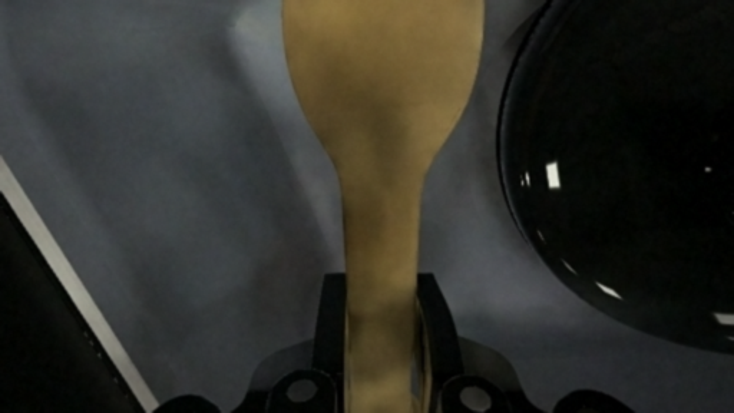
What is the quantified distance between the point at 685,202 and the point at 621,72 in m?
0.033

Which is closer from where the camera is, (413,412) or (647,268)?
(647,268)

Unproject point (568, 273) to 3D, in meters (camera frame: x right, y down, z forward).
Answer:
(0.056, 0.018, 0.115)

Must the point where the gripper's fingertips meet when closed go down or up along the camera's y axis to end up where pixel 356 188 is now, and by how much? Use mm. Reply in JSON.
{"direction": "up", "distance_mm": 32}

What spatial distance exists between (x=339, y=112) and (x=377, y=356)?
0.066m

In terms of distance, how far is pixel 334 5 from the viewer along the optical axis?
81mm

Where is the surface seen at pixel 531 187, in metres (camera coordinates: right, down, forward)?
(0.043, -0.005, 0.109)

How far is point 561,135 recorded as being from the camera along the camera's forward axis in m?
0.100

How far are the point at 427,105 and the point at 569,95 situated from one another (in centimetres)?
3.6

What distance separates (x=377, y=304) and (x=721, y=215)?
80 mm

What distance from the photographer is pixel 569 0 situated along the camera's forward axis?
0.093 meters

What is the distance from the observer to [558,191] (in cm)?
10.6

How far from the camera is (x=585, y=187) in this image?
0.335 ft

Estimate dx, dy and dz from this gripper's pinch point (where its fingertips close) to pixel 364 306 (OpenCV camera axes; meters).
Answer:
(-0.005, -0.002, -0.012)

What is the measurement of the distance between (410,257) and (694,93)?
2.70 inches

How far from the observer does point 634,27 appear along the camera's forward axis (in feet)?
0.284

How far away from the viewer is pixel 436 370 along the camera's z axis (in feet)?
0.266

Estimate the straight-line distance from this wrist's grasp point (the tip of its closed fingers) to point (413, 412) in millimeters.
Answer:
35

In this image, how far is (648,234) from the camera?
10.0cm

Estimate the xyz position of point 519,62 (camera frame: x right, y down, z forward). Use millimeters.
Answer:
(39, -37, 107)

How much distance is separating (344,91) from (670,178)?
75mm

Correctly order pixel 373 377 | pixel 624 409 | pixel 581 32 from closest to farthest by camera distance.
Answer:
pixel 624 409 < pixel 581 32 < pixel 373 377

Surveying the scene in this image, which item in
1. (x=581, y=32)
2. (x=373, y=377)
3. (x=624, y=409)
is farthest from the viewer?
(x=373, y=377)

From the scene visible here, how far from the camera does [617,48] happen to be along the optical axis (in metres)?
0.089

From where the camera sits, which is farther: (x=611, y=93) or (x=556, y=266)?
(x=556, y=266)

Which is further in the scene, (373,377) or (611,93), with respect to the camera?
(373,377)
